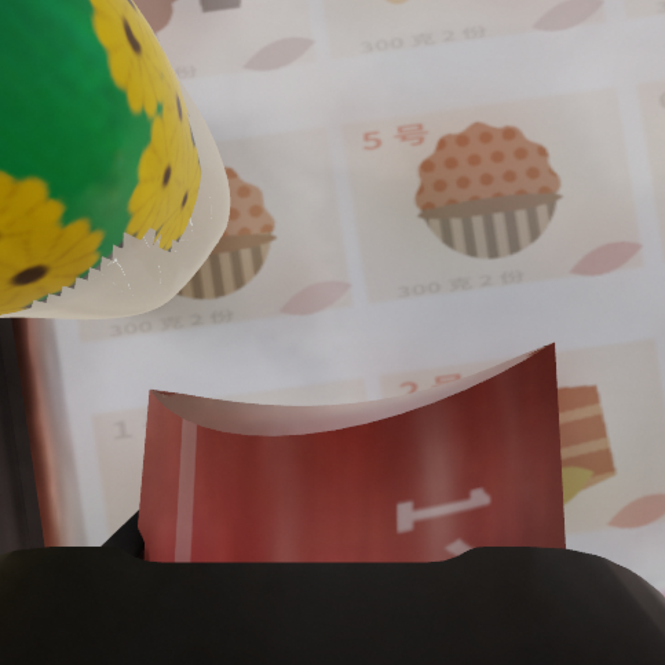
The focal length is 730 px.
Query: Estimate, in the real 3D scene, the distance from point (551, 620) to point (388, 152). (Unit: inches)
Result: 7.2 inches.
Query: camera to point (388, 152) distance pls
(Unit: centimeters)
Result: 20.6 centimeters.
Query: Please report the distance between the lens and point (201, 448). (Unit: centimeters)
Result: 12.0 centimeters.
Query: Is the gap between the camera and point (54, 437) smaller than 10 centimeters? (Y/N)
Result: N.
